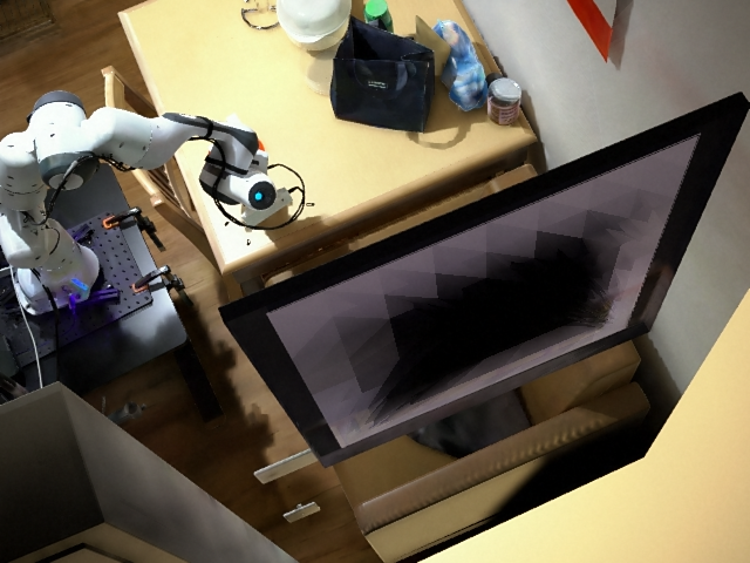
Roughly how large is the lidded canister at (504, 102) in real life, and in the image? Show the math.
Actual size: about 12.7 cm
Opposite edges: (504, 77), (504, 125)
Apparent size = 125 - 77 = 48 px
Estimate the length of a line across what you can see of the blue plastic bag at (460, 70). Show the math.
Actual size: about 26.4 cm
Opposite edges: (437, 20), (477, 107)
Apparent size = sqrt((477 - 437)^2 + (107 - 20)^2) = 96 px
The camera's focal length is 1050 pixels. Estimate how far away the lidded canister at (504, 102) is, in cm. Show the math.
Distance from the camera = focal length * actual size / apparent size = 1050 * 12.7 / 48 = 277.8 cm
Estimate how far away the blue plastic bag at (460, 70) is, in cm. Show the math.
Distance from the camera = focal length * actual size / apparent size = 1050 * 26.4 / 96 = 288.8 cm
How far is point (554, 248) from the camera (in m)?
1.385
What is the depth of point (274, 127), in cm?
286.6
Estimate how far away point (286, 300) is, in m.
1.211
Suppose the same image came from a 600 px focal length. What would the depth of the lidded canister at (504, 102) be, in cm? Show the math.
Distance from the camera = focal length * actual size / apparent size = 600 * 12.7 / 48 = 158.8 cm
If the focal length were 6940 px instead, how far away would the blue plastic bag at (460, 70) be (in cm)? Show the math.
Distance from the camera = focal length * actual size / apparent size = 6940 * 26.4 / 96 = 1908.5 cm
